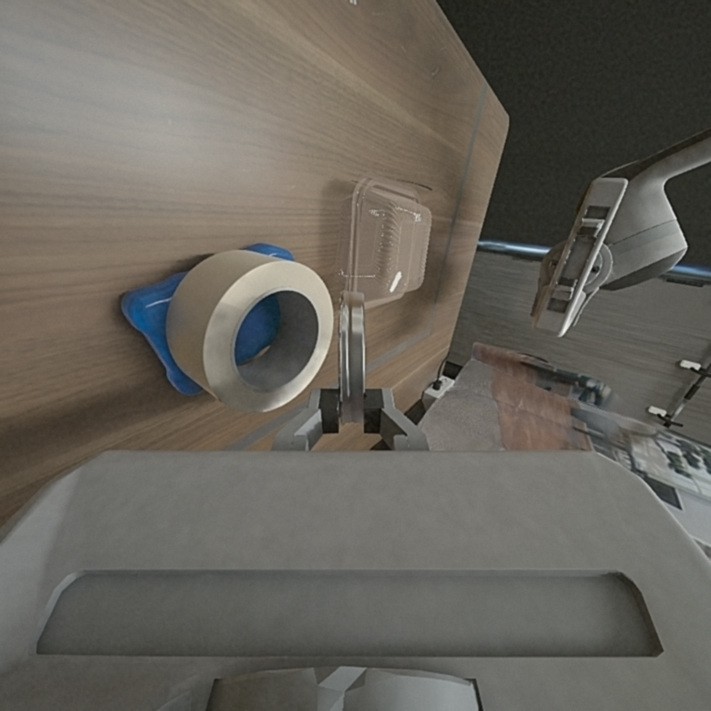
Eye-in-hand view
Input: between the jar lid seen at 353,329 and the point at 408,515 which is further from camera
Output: The jar lid seen at 353,329, by depth.
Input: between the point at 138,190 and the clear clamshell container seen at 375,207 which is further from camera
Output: The clear clamshell container seen at 375,207, by depth.
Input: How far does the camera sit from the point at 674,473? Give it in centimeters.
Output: Roughly 63.9 cm.
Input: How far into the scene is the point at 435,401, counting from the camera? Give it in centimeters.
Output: Roughly 78.0 cm.
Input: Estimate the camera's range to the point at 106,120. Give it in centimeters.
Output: Approximately 15.4 cm.
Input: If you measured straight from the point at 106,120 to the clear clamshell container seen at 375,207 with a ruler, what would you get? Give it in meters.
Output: Approximately 0.200 m.
